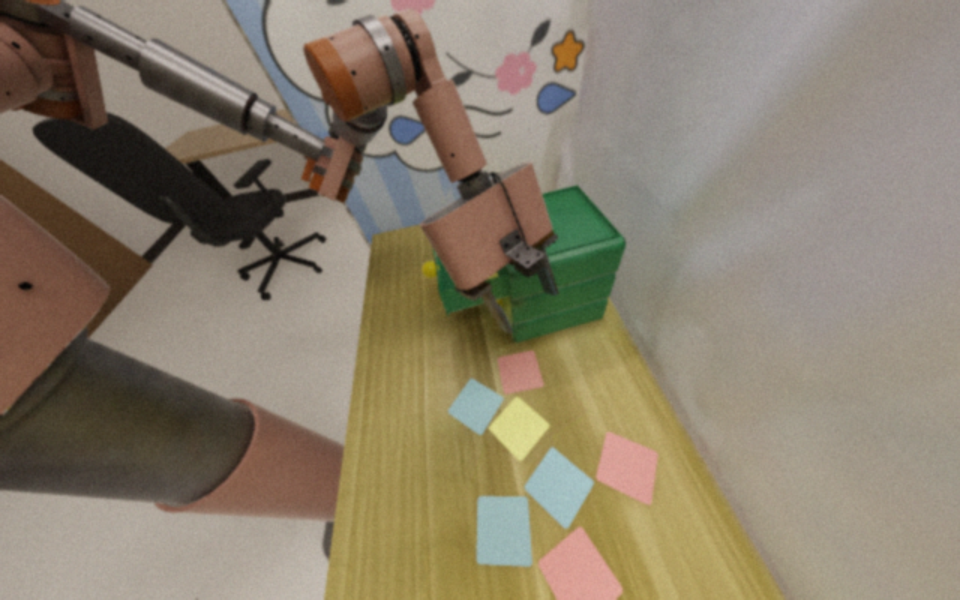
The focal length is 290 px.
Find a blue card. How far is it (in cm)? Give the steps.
Pixel: (572, 485)
Endpoints: (543, 507), (576, 466)
Size in pixels = sqrt((576 - 543)^2 + (507 - 466)^2) = 53 px
Physical size: about 7.8 cm
Depth = focal length * physical size / size in pixels = 290 * 7.8 / 53 = 42.7 cm
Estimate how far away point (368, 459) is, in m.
0.512
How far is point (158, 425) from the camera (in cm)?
37.5
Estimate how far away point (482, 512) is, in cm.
43.7
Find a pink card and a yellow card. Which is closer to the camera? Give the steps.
Pink card: at (582, 561), depth: about 38.6 cm
Yellow card: at (522, 432), depth: about 49.7 cm
Compare the depths: 38.6 < 49.7
Answer: pink card
